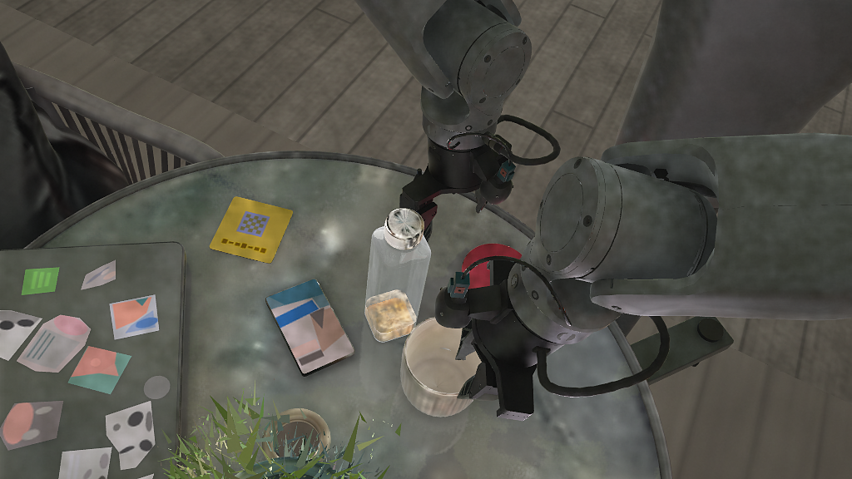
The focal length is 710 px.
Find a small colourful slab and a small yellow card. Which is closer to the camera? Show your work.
Small colourful slab: pixel (324, 336), depth ≈ 78.7 cm
Small yellow card: pixel (268, 227), depth ≈ 86.9 cm
Depths: 78.7 < 86.9
Closer to the camera: small colourful slab
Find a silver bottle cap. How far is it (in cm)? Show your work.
Pixel: (407, 226)
Opposite edges: (401, 249), (406, 208)
Apparent size = √((406 - 401)² + (249 - 208)²) = 41 px
Real size ≈ 4.0 cm
Distance = focal length × real size / apparent size = 710 × 4.0 / 41 = 69.3 cm
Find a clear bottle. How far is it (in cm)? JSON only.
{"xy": [389, 304], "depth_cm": 72.6}
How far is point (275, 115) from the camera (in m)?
1.99
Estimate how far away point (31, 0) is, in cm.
214.3
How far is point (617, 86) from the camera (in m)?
2.26
